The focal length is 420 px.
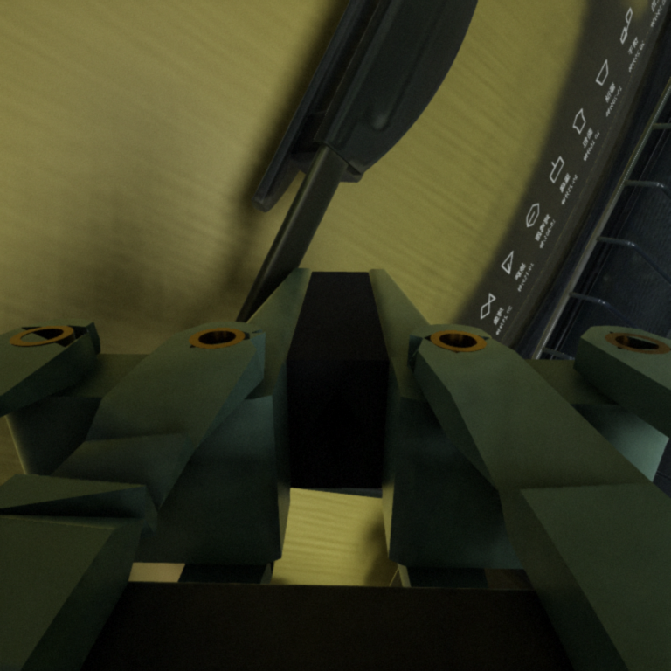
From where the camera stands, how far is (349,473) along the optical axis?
62 mm

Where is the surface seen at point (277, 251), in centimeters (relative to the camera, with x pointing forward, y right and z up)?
(10.1, -1.4, 2.0)

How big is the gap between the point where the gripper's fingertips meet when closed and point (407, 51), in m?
0.068

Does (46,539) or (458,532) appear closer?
(46,539)

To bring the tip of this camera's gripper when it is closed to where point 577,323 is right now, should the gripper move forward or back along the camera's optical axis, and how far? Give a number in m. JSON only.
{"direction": "forward", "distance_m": 0.104}

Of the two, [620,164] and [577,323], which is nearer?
[620,164]

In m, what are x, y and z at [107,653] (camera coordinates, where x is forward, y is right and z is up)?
(0.021, -0.011, -0.016)

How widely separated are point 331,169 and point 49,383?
81mm

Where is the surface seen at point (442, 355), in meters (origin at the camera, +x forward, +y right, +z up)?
(0.043, 0.011, -0.002)

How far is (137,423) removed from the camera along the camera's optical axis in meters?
0.033

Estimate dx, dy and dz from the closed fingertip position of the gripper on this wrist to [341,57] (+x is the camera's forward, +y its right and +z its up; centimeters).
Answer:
(1.8, 0.1, 7.6)

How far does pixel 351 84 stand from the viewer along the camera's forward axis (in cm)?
9.8

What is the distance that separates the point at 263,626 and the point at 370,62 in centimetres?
11.2

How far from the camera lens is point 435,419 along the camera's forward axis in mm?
44

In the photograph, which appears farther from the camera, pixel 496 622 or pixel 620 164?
pixel 620 164

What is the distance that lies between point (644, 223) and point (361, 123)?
184 millimetres

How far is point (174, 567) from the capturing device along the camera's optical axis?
0.156 m

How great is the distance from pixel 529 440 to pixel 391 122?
9.9cm

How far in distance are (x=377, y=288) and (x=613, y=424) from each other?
0.049 metres

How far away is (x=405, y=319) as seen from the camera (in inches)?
2.63

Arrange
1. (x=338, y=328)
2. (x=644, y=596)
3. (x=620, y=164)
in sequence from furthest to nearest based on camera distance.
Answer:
(x=620, y=164)
(x=338, y=328)
(x=644, y=596)

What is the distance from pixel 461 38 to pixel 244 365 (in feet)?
0.384

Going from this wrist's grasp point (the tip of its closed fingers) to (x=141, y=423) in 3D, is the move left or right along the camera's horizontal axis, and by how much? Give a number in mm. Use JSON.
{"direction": "left", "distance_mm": 16}

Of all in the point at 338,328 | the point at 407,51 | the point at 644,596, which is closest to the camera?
the point at 644,596

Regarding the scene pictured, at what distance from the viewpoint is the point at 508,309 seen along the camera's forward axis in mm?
165

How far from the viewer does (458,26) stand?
11.0 centimetres

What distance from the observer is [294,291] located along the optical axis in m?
0.081
